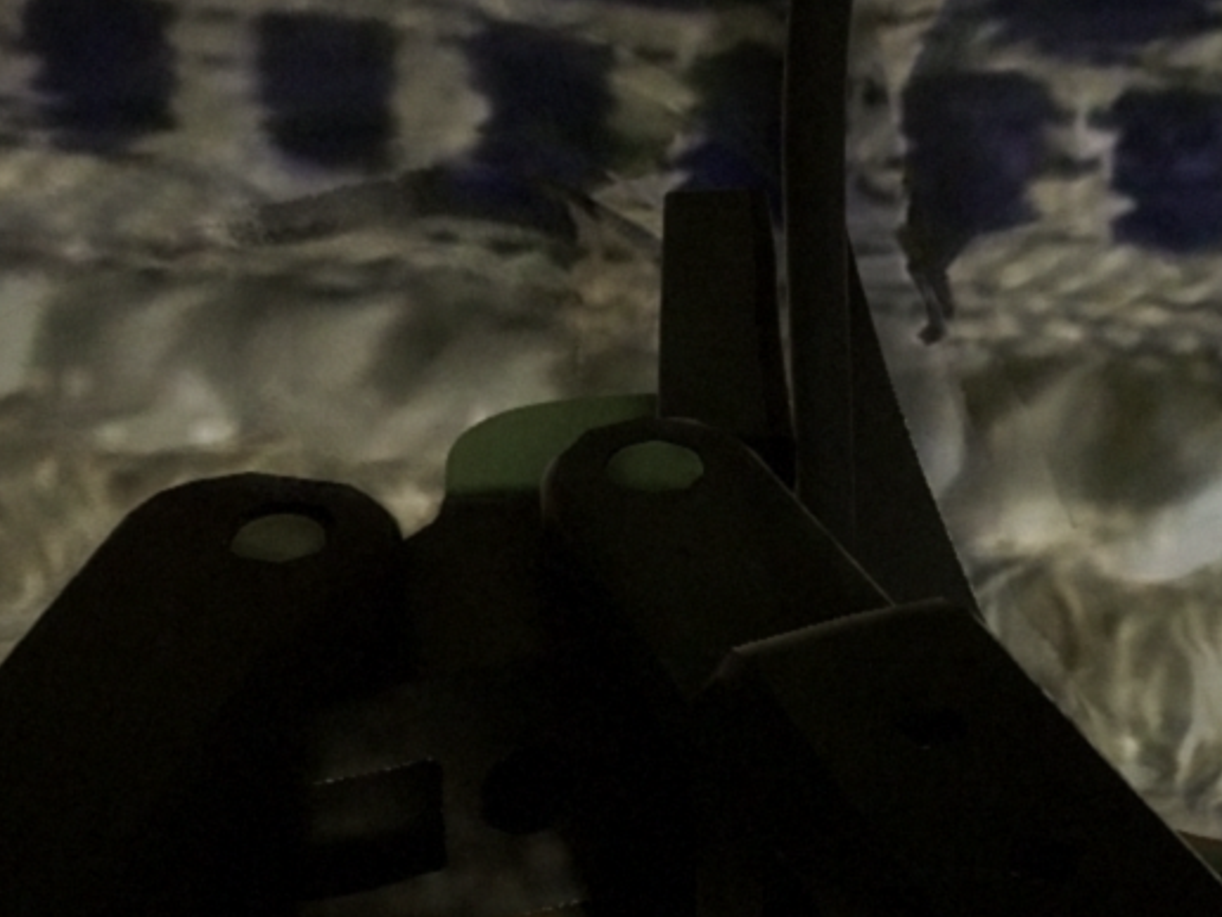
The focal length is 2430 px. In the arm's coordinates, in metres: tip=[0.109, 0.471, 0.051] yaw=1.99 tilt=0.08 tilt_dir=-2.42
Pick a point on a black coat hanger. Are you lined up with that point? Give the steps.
Black coat hanger: pixel (858, 444)
Going straight down, the gripper lands at: (998, 47)
Gap right in the picture ~ -0.014 m
Gap up in the picture ~ -0.038 m
Picture right, in the arm's axes = (cos(yaw), sin(yaw)) = (cos(1.99), sin(1.99)) = (-0.407, 0.913)
Picture up, in the arm's axes = (-sin(yaw), cos(yaw)) = (-0.913, -0.407)
Move = gap right * picture right + gap up * picture up = -0.014 * (-0.407, 0.913) + (-0.038) * (-0.913, -0.407) = (0.040, 0.003) m
Goal = tip + move = (0.109, 0.471) + (0.040, 0.003) = (0.149, 0.474) m
Length of the move = sqrt(0.040**2 + 0.003**2) = 0.040 m
Lined up (within 0.02 m)? 0.040 >= 0.02, so no
